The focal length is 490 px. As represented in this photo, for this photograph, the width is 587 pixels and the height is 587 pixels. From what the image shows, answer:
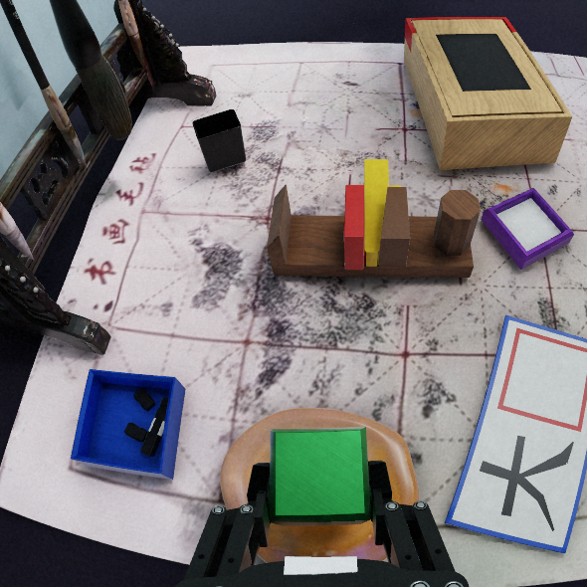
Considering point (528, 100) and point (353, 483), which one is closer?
point (353, 483)

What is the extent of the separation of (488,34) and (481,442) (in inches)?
13.66

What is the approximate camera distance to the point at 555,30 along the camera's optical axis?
18.41 inches

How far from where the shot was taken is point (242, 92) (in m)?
0.446

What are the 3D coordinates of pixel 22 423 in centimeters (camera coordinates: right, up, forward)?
(-18.5, -9.4, 29.7)

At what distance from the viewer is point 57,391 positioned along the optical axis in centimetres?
30.8

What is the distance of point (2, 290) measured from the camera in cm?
27.0

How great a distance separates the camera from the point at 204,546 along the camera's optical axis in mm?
155

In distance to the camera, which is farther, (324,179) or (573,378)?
(324,179)

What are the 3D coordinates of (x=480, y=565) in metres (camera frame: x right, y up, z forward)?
(0.099, -0.152, 0.229)

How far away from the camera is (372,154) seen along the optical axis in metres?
0.385

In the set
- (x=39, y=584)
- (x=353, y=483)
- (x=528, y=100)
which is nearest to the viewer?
(x=353, y=483)

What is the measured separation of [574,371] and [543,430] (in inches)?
1.75

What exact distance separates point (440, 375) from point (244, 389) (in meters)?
0.119

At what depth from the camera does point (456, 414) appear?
27.5cm

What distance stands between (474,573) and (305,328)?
18.1 centimetres

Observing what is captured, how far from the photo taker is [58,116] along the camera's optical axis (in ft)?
0.937
